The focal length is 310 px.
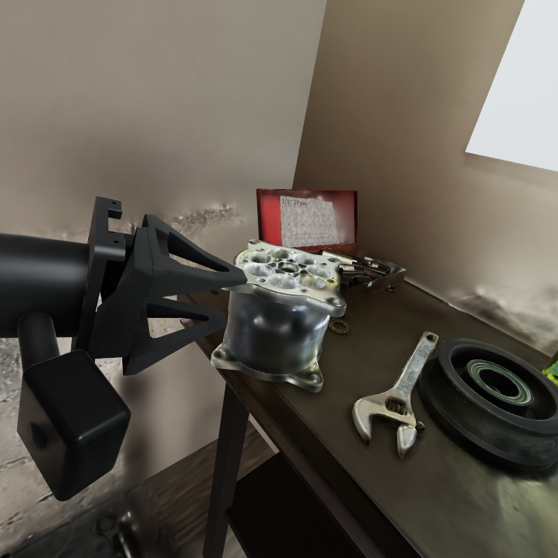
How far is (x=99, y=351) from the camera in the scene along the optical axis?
0.637 feet

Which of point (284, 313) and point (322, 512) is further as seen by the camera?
point (322, 512)

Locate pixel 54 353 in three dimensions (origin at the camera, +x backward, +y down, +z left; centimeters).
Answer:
(-15.7, 3.4, 10.3)

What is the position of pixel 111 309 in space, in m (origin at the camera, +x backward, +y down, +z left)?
(-0.183, 0.016, 0.091)

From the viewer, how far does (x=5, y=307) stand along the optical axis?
163 millimetres

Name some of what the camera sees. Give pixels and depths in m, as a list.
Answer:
- silver adjustable wrench (386, 410): 0.317 m
- black pulley (514, 411): 0.302 m

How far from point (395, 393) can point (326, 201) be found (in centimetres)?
40.2

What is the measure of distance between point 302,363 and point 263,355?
0.151 feet

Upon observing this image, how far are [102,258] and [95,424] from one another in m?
0.076

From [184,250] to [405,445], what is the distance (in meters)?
0.257

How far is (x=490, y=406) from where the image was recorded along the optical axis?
28.6 centimetres

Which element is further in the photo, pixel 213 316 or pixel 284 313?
pixel 284 313

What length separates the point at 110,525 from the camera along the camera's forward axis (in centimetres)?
94.9

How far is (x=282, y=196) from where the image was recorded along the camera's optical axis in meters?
0.553

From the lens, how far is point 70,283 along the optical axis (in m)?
0.175

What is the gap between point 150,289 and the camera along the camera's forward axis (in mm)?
180

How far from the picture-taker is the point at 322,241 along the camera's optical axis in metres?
0.632

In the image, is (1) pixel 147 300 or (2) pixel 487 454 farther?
(2) pixel 487 454
